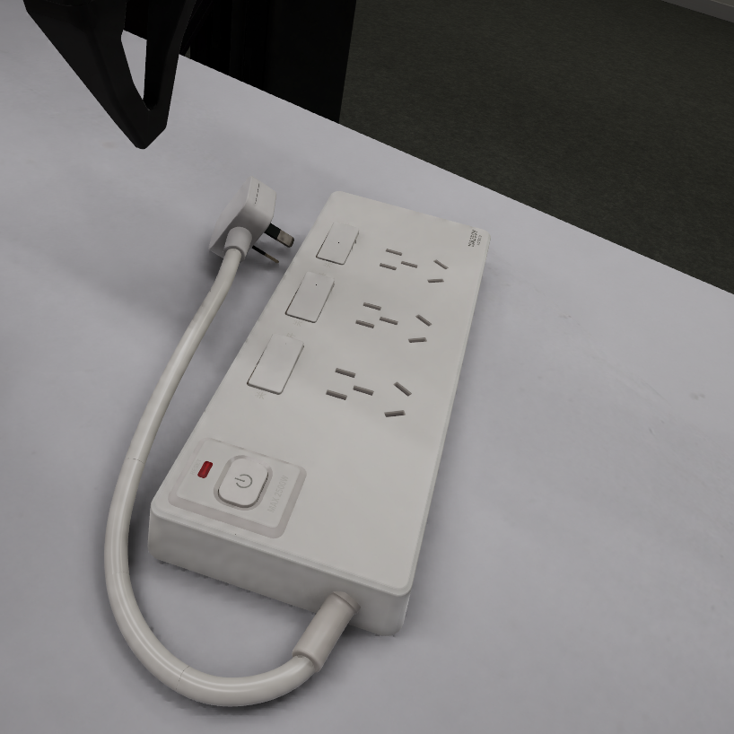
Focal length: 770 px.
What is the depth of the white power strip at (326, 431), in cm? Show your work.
Actual span ~ 8.7 cm
Edge pixels: (209, 403), (440, 458)
Span in pixels = sqrt((440 - 209)**2 + (458 - 403)**2) = 237 px
Distance = focal length * actual span / span in pixels = 770 * 8.7 / 237 = 28.3 cm
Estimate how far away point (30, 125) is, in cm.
47.0
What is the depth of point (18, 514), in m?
0.266
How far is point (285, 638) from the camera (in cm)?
24.3
